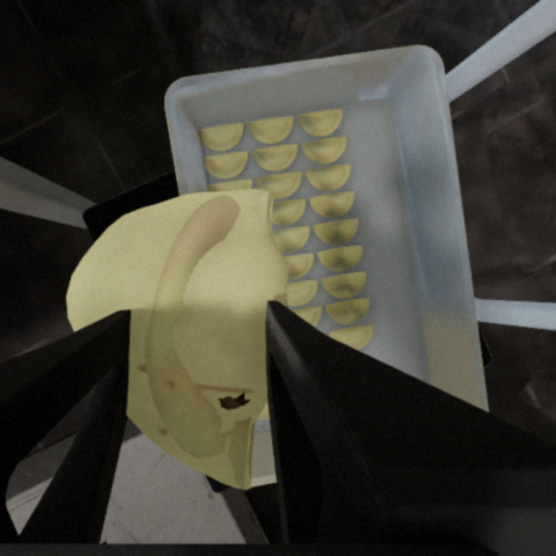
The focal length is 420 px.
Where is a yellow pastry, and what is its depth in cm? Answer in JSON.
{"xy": [348, 287], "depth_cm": 45.6}
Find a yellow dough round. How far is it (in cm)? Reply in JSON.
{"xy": [190, 247], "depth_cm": 11.2}
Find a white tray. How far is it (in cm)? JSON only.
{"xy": [417, 336], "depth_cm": 47.7}
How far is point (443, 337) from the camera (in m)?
0.447
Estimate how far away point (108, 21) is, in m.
0.849
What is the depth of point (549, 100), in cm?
91.1
